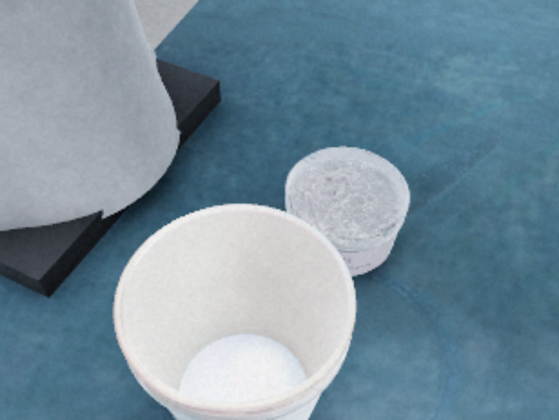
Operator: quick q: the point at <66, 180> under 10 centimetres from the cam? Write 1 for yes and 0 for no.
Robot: 0
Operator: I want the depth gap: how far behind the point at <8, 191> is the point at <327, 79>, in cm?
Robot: 12.6 centimetres
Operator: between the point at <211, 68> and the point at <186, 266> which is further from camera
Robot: the point at <211, 68>
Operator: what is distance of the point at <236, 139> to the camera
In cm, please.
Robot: 35.7 centimetres
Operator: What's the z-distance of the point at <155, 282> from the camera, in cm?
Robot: 19.6 centimetres
